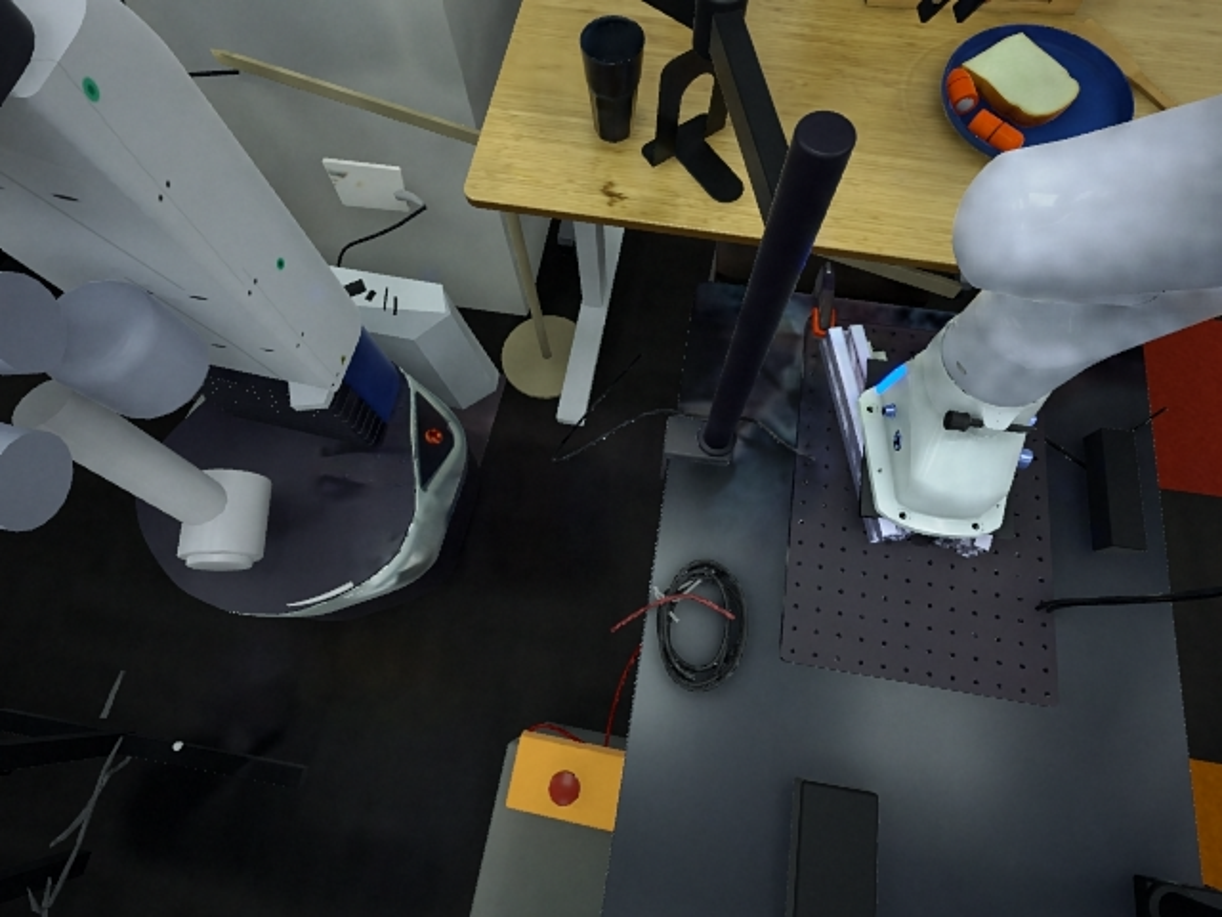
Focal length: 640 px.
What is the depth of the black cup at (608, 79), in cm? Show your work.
Physical size: about 6.4 cm
Opposite edges: (586, 79), (639, 79)
Size in pixels = 639 - 586 = 53 px
Depth = focal length * physical size / size in pixels = 640 * 6.4 / 53 = 77.3 cm
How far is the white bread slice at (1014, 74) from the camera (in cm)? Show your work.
Physical size: about 13.2 cm
Opposite edges: (989, 49), (1055, 116)
Size in pixels = sqrt((1055 - 989)^2 + (116 - 49)^2) = 94 px
Depth = focal length * physical size / size in pixels = 640 * 13.2 / 94 = 89.9 cm
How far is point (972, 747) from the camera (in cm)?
70.3
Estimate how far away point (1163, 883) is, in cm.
63.3
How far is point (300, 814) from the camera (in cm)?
135.2
